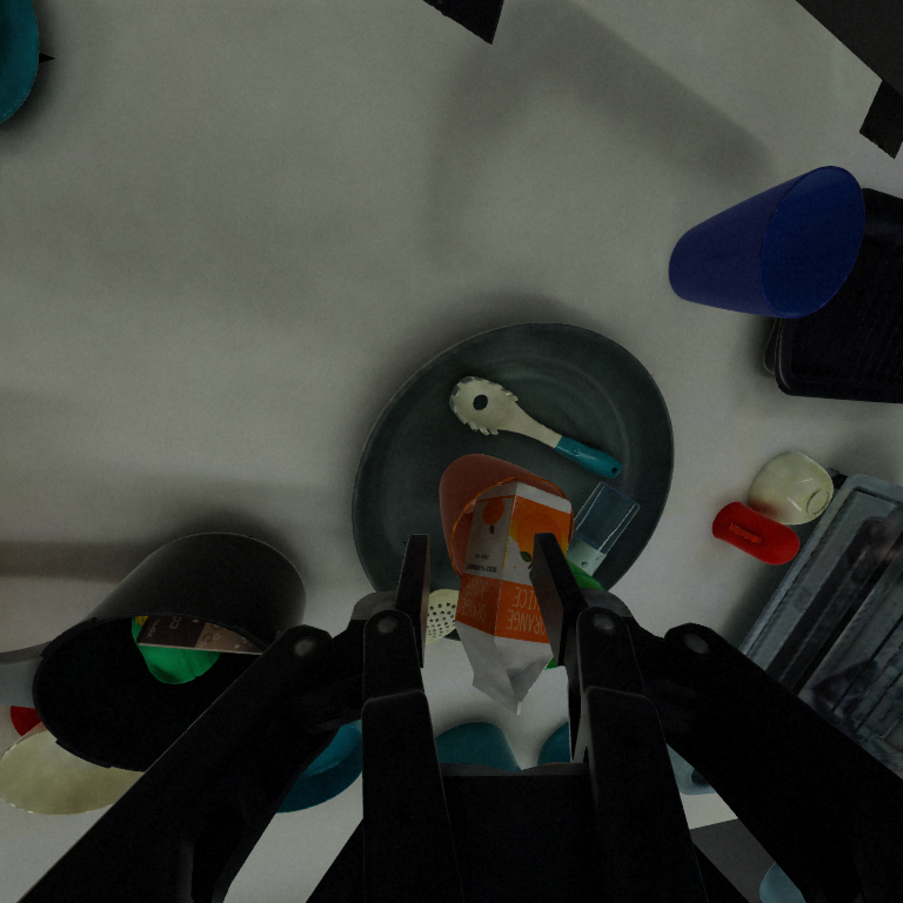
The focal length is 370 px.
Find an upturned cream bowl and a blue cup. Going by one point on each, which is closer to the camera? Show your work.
Upturned cream bowl: at (797, 497), depth: about 36.0 cm
Blue cup: at (754, 241), depth: about 20.9 cm
Comparison: 20.9 < 36.0
Answer: blue cup
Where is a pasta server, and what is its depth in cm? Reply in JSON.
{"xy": [502, 400], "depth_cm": 26.9}
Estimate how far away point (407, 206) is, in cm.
22.4
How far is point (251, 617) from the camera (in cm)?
19.5
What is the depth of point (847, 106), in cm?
27.9
